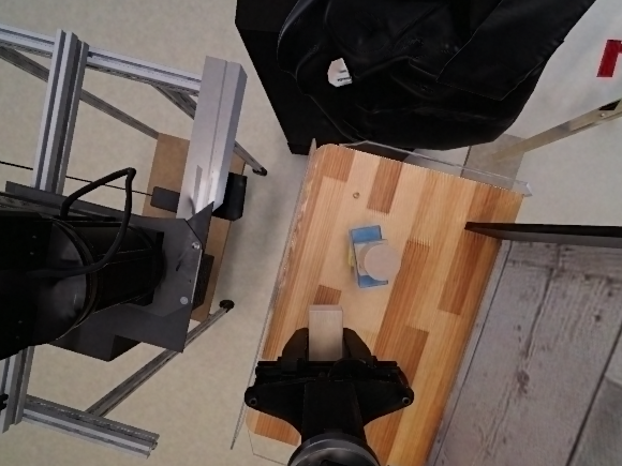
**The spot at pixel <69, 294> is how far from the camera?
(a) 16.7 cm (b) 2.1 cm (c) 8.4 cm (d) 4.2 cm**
(a) 16.7 cm

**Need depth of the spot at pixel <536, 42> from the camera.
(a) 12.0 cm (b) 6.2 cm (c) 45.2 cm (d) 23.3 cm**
(d) 23.3 cm

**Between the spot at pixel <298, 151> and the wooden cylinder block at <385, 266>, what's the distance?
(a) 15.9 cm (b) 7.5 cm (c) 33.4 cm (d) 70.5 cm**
(d) 70.5 cm

